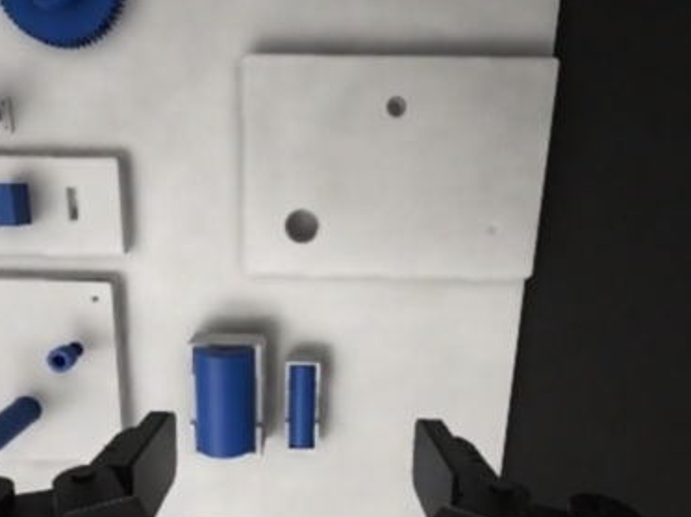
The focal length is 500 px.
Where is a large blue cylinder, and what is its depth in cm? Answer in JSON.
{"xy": [230, 417], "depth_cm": 26.2}
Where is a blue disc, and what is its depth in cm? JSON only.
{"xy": [43, 0], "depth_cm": 22.9}
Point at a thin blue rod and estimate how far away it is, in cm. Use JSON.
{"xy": [299, 393], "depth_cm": 27.6}
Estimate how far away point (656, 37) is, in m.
0.248
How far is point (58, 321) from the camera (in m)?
0.278
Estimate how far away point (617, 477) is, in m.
0.305
